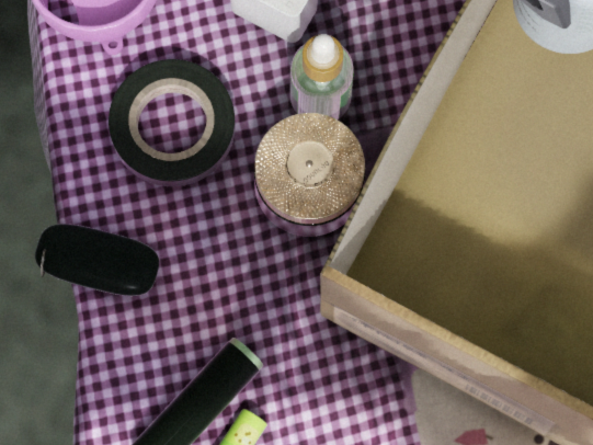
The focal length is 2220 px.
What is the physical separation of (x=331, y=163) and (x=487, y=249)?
94 millimetres

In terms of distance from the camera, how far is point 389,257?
1.108m

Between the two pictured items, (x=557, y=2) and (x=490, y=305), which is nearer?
(x=557, y=2)

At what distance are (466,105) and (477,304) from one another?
4.02 inches

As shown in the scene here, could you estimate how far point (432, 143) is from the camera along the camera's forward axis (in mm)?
1121

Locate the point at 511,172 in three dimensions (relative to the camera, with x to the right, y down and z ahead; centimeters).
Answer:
(10.8, -2.5, 111.8)

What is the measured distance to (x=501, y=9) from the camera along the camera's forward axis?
1137 millimetres

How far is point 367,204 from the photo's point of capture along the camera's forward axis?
3.403 feet

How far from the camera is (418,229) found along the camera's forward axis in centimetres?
111.1

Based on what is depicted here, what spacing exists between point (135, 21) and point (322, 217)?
146mm

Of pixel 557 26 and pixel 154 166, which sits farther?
pixel 154 166

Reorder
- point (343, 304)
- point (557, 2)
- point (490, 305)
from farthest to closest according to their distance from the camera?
point (490, 305) → point (343, 304) → point (557, 2)

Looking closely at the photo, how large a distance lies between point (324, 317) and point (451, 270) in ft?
0.220

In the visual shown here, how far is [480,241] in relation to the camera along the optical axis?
1.110 meters

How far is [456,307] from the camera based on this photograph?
43.42 inches

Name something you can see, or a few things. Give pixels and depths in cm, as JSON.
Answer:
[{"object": "white charger plug", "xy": [277, 7], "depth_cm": 109.3}, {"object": "black case", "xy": [97, 266], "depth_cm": 109.4}, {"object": "black tape roll", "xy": [174, 172], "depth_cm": 110.6}]

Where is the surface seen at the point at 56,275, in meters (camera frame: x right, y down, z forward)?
(-0.119, 0.026, 1.097)

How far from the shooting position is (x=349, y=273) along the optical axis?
1106 millimetres
